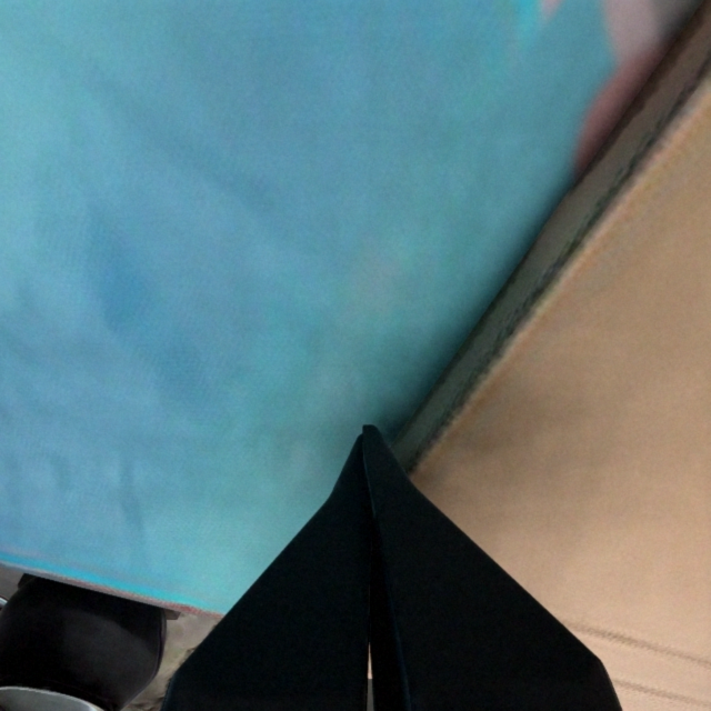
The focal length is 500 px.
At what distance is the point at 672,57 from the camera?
0.261 ft

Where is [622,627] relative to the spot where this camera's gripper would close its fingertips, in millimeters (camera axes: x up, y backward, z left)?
(-56, -24, -75)

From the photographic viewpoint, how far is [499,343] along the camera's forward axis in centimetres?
9.6

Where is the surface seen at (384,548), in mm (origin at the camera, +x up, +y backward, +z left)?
(-26, -67, -4)

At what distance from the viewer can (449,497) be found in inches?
4.62

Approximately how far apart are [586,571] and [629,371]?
0.211 ft

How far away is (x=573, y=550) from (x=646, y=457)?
3.4cm

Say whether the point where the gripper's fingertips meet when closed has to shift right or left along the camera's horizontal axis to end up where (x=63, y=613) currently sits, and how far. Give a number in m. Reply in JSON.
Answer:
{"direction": "left", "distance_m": 0.602}

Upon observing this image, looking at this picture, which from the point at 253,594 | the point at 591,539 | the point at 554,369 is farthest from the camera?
the point at 591,539

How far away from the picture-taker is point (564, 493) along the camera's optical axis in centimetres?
11.6

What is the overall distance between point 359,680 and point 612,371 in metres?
0.075

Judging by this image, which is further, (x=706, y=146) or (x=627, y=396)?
(x=627, y=396)

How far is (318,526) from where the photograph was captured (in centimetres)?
7.7

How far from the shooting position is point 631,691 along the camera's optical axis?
0.550 feet

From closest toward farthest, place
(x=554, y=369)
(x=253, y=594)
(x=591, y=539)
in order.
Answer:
(x=253, y=594)
(x=554, y=369)
(x=591, y=539)

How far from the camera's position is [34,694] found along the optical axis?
1.028 m

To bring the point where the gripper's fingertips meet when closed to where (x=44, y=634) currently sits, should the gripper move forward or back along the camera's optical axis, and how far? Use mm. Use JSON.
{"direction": "forward", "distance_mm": 891}

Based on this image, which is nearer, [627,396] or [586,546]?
[627,396]

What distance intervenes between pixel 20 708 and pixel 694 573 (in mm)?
1405

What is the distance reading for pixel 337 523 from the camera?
0.078m

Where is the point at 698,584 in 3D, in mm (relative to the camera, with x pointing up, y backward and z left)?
(-62, -135, -92)

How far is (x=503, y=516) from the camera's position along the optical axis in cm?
12.1

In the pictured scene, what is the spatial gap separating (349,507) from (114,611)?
1.223m

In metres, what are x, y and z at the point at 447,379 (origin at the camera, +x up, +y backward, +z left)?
(-0.005, -0.112, -0.020)

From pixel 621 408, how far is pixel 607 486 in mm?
23

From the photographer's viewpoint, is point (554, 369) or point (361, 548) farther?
point (554, 369)

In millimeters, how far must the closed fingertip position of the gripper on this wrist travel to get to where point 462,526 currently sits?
30
